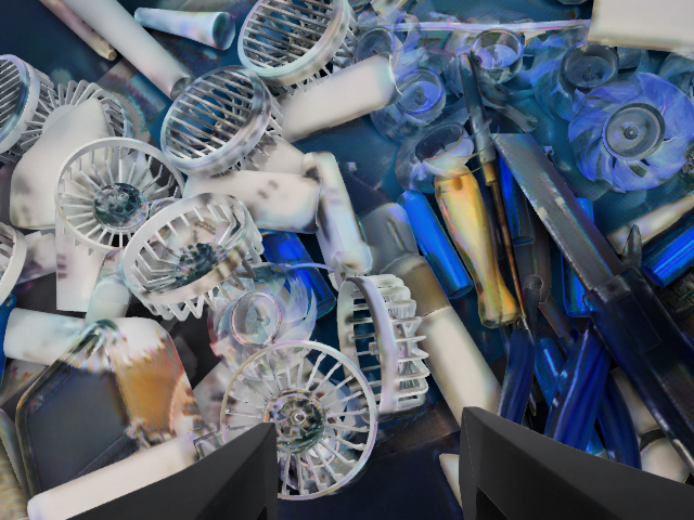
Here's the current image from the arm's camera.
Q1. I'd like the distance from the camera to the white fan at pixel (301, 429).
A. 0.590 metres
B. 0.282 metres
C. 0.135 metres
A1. B

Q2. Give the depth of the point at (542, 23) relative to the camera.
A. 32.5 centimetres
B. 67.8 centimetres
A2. A

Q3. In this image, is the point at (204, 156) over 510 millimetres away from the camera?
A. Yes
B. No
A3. B

